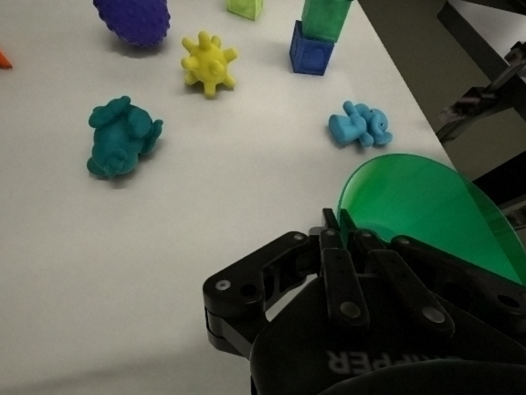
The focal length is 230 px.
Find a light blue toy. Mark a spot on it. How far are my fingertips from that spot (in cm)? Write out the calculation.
Where the fingertips would meet: at (333, 220), depth: about 17.0 cm
Light blue toy: at (365, 128), depth: about 31.5 cm
Ahead = object depth - fingertip depth = 31.5 - 17.0 = 14.5 cm
Right of the fingertips: about 7.4 cm
Down from the fingertips: about -11.3 cm
Total distance = sqrt(ahead^2 + right^2 + down^2) = sqrt(14.5^2 + 7.4^2 + (-11.3)^2) = 19.8 cm
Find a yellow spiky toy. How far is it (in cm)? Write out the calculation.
Location: (202, 63)
Edge pixels: (180, 63), (228, 65)
Size in pixels = sqrt((228 - 180)^2 + (65 - 63)^2) = 48 px
Physical size: about 5.7 cm
Depth = focal length * physical size / size in pixels = 230 * 5.7 / 48 = 27.3 cm
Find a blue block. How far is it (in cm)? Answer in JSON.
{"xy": [305, 56], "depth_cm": 35.3}
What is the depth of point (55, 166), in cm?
22.5
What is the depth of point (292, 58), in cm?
38.2
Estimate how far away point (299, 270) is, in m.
0.12
